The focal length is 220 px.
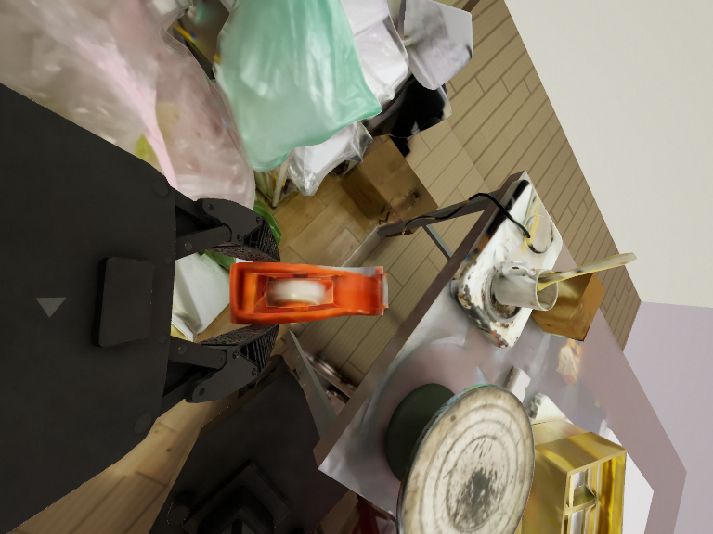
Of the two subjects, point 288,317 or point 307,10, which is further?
point 307,10

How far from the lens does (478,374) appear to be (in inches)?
19.94

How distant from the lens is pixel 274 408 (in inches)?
30.98

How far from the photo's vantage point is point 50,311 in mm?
44

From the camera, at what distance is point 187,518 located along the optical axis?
0.666 metres

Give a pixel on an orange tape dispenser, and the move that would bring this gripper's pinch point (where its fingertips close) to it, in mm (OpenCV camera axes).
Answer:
(271, 286), offset (8, -8, -31)

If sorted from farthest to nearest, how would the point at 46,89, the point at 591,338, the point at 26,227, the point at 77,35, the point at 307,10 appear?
the point at 591,338 → the point at 77,35 → the point at 46,89 → the point at 307,10 → the point at 26,227

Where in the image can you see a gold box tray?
(543, 436)

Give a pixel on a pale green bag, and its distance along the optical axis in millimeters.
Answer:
(288, 83), 259 millimeters

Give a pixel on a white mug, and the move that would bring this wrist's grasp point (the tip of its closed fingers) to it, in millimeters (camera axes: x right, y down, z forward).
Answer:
(515, 294), offset (388, 32, 243)

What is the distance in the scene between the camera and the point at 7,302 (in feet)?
0.128

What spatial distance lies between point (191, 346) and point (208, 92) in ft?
1.837

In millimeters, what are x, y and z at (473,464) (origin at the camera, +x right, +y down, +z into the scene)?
(174, 295, 330)

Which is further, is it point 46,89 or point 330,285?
point 46,89

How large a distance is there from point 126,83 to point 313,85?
0.310m

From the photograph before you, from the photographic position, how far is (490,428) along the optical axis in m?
0.346

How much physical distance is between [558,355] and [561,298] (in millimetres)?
198

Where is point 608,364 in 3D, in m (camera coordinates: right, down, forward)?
(0.867, 0.337, 0.763)

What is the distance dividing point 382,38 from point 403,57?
6.1 centimetres

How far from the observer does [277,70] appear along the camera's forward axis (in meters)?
0.255

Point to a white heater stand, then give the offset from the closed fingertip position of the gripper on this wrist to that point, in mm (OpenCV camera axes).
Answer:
[478, 272], offset (326, -12, 264)

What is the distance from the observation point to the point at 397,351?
42.3 centimetres
